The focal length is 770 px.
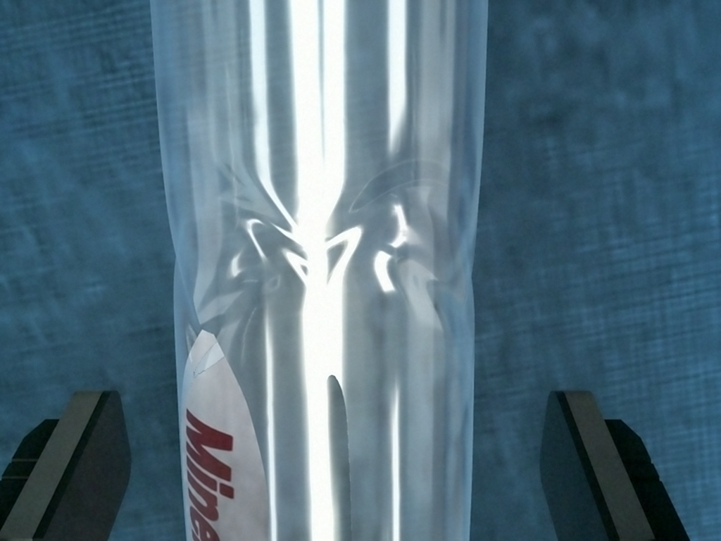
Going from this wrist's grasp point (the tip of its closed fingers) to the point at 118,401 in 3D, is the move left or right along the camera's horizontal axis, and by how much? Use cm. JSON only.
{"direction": "left", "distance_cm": 4.0}

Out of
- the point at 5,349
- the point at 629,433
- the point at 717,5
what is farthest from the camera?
the point at 5,349

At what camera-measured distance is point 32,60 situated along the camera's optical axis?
17.4cm

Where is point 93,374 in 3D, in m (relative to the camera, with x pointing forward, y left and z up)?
(0.196, 0.068, -0.026)

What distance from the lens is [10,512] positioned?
0.119 m

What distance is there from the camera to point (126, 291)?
0.623ft

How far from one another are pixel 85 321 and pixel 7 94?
0.185ft

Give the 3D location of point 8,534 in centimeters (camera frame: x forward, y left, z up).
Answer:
(11.0, 5.0, -3.7)

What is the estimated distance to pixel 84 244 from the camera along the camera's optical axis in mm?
187

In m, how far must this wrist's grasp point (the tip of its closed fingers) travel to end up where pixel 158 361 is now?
0.065

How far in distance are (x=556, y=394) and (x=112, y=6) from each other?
4.93 inches

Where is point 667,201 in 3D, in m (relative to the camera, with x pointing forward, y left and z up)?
(0.184, -0.073, 0.016)

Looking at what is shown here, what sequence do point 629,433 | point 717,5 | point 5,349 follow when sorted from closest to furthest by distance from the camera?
point 629,433 → point 717,5 → point 5,349

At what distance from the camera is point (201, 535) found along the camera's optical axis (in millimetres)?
149

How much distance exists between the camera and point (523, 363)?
0.643 ft

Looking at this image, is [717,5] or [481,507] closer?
[717,5]

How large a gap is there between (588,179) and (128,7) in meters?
0.112

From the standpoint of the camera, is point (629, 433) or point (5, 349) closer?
point (629, 433)

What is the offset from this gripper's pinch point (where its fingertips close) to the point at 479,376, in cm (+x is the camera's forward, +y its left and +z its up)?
(4.7, -3.5, 0.1)

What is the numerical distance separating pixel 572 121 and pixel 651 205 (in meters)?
0.028

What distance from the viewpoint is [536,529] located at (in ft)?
0.689

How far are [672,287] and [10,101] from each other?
0.535ft

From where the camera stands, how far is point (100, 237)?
0.186 meters

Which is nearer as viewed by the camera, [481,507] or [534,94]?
[534,94]

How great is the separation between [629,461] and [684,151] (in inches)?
3.33

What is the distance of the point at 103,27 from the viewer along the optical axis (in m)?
0.173

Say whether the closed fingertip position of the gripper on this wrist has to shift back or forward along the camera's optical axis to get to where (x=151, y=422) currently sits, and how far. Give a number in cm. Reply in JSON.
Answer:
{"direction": "forward", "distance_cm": 5.0}
